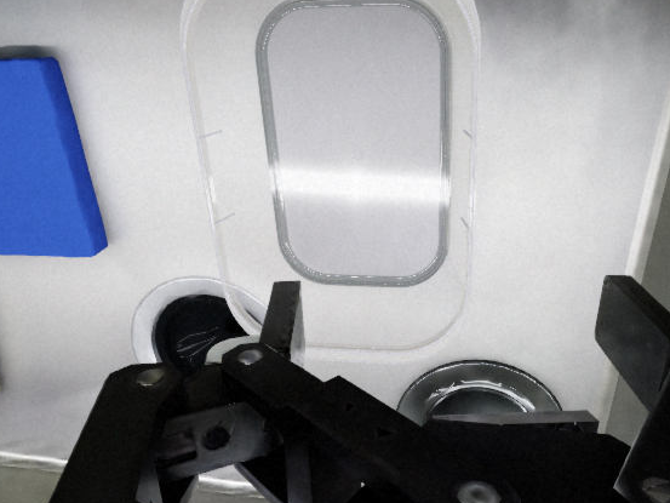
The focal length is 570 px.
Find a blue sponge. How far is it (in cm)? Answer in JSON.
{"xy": [46, 173], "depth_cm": 32.8}
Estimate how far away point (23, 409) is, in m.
0.435
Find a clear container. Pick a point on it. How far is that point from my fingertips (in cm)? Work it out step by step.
Where the fingertips would meet: at (445, 289), depth ≈ 17.6 cm
Clear container: at (299, 150), depth ≈ 31.7 cm
Forward = object depth − fingertip depth = 31.7 − 17.6 = 14.1 cm
Right of the fingertips ≈ -6.7 cm
Down from the fingertips ≈ -7.6 cm
Straight-line distance = √(forward² + right² + down²) = √(14.1² + (-6.7)² + (-7.6)²) = 17.4 cm
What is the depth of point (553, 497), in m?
0.085
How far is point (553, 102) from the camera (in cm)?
29.1
